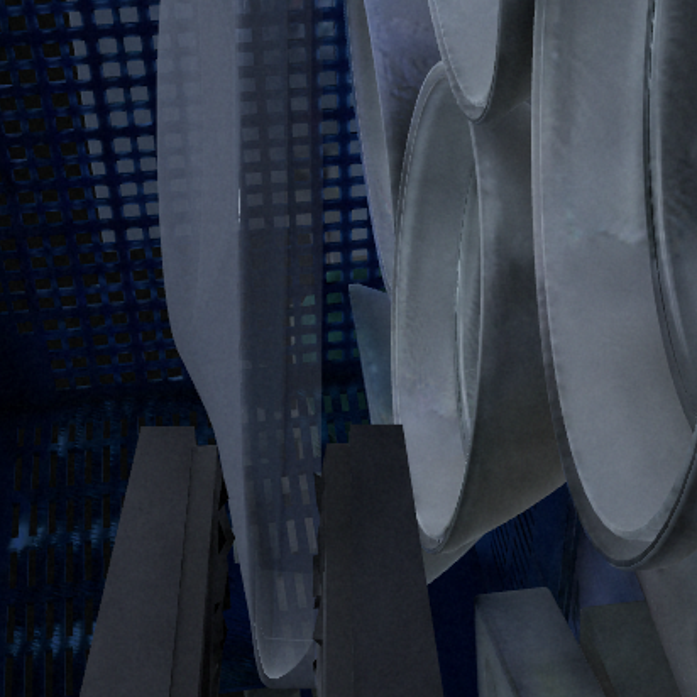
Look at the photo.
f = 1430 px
Question: Which is more close to camera, the spot at (129, 418) or the spot at (403, 499)?
Answer: the spot at (403, 499)

Question: Kindly provide the distance between the spot at (78, 648) and the spot at (180, 601). In m, please.
Answer: 0.887 metres

Question: Tell me: the spot at (344, 403) or the spot at (14, 197), which is nearer the camera?
Answer: the spot at (14, 197)

